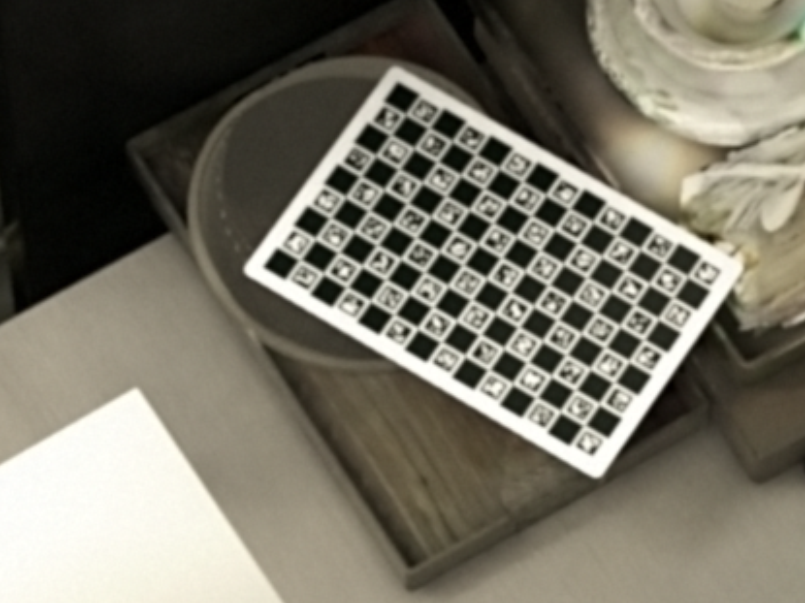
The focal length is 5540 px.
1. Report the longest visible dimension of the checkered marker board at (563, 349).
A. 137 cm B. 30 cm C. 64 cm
B. 30 cm
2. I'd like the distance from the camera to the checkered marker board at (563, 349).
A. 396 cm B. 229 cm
A. 396 cm
